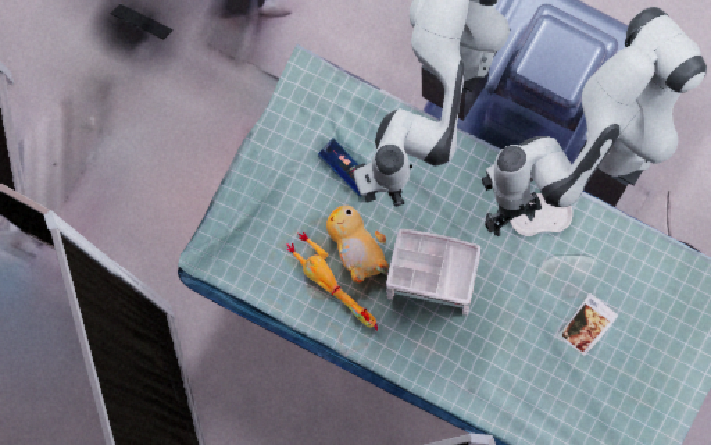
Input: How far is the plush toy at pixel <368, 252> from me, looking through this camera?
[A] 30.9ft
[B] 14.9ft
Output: [B]
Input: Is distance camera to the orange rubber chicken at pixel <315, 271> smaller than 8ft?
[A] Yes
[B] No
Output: [B]
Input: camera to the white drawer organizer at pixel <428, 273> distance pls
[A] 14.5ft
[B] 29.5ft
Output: [A]
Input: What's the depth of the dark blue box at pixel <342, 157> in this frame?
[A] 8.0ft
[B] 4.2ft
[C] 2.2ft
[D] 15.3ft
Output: [D]
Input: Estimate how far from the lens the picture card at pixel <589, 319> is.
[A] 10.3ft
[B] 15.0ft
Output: [B]
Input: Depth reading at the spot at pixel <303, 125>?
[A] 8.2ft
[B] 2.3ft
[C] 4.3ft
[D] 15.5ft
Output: [D]
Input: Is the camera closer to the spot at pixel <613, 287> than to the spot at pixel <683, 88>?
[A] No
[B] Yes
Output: [A]
